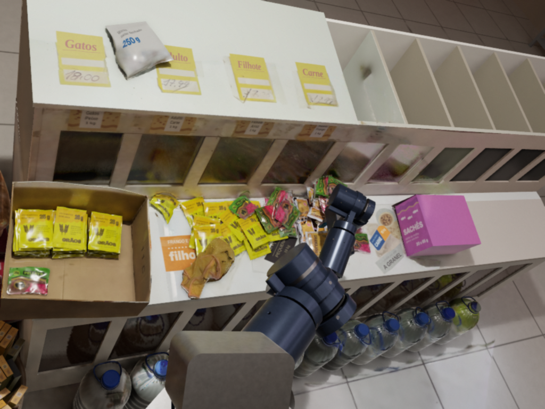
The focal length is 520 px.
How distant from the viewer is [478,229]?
2126mm

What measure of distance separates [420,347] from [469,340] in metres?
0.42

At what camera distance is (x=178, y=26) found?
4.424 ft

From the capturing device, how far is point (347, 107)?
1516 millimetres

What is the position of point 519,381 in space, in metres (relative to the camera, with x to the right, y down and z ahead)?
(1.266, 0.903, 2.681)

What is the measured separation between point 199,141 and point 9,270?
1.852 ft

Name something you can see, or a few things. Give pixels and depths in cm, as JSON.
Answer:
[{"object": "purple carton", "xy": [438, 213], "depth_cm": 185.0}, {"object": "boxed yellow packet", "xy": [103, 227], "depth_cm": 137.6}, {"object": "open brown cardboard box", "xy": [86, 277], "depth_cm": 134.8}]

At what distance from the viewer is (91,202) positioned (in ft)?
4.42

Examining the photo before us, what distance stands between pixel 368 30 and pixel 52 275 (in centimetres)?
124.1

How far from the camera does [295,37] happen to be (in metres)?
1.54

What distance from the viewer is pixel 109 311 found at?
127.5 cm

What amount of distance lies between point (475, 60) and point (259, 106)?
3.781ft

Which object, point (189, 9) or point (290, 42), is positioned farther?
point (290, 42)

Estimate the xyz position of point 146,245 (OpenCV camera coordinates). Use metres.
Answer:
(-0.319, 0.104, 1.321)

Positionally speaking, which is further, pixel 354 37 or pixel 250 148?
pixel 354 37

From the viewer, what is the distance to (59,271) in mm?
1324

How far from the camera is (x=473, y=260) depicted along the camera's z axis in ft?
6.67

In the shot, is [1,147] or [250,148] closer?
[250,148]
